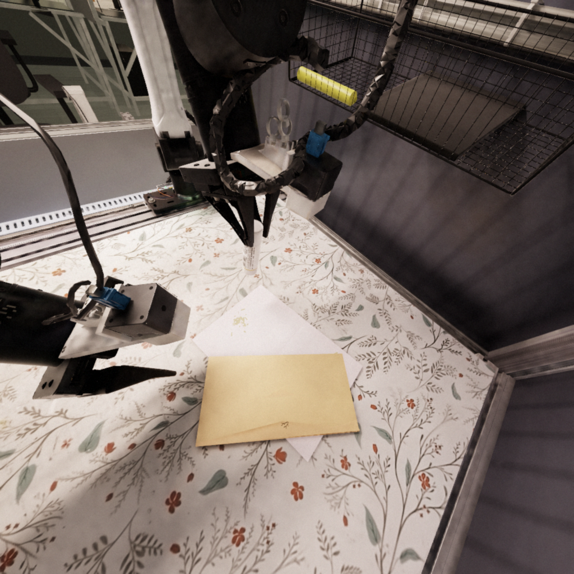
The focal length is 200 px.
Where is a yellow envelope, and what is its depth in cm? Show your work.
Location: (241, 403)
Edges: (201, 401), (349, 388)
Size in pixels = sqrt((349 - 201)^2 + (401 - 388)^2) = 149 px
Real size: about 22.1 cm
Depth = focal length * real size / size in pixels = 200 * 22.1 / 149 = 29.7 cm
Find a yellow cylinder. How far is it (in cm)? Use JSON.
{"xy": [301, 70], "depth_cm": 30.5}
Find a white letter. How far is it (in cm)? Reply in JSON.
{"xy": [272, 317], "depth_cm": 37.5}
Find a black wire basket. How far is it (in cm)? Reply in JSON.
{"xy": [539, 13], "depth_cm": 21.6}
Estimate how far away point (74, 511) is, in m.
0.21
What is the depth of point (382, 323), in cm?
40.7
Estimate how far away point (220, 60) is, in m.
0.13
